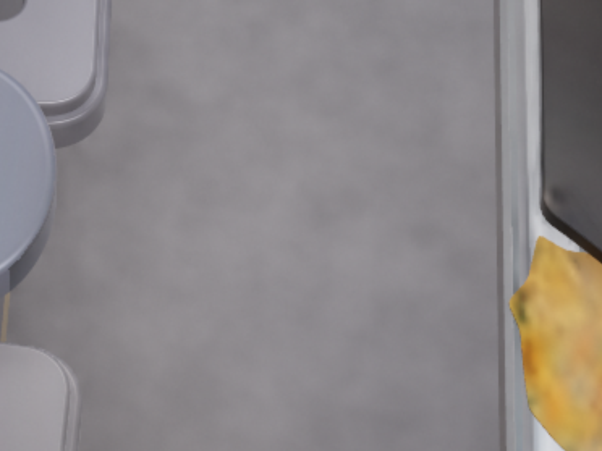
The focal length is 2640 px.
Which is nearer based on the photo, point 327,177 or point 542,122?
point 542,122

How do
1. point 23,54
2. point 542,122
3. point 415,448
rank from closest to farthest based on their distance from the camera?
1. point 542,122
2. point 23,54
3. point 415,448

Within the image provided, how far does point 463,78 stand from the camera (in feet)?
3.781

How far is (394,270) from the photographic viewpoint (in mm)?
1103

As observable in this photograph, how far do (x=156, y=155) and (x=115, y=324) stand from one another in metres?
0.082

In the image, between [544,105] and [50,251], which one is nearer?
[544,105]

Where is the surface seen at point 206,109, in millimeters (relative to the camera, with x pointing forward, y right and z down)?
(1133, -41, -50)

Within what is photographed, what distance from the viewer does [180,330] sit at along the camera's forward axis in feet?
3.544

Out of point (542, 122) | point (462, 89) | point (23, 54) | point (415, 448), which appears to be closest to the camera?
point (542, 122)

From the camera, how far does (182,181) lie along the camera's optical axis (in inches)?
43.88

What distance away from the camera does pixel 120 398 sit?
106.3cm

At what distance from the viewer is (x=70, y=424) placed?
21.36 inches

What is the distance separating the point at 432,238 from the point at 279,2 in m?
0.133

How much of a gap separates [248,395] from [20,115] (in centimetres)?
59.8

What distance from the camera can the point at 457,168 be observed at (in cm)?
113.0

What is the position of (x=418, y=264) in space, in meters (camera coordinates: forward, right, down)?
(1.105, 0.049, 0.016)

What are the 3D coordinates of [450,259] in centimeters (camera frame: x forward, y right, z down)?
(110.8, 6.3, 1.4)

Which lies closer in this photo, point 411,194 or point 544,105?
point 544,105

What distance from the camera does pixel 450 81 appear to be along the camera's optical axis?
1151 mm

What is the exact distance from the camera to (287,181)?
1.119 meters

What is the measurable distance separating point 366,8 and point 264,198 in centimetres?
10.8

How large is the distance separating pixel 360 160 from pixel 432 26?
0.256 ft

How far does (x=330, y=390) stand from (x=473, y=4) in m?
0.204
